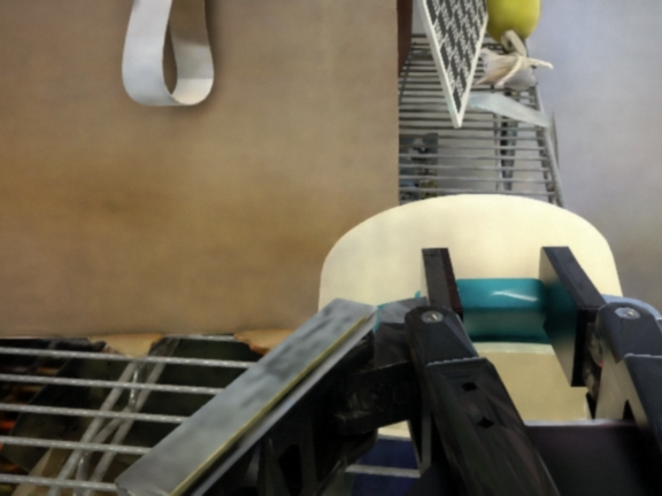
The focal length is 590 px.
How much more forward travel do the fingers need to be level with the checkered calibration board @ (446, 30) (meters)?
0.394
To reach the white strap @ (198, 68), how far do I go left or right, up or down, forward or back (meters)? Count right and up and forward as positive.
-0.130, +0.041, +0.167
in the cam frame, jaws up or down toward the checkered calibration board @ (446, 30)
up
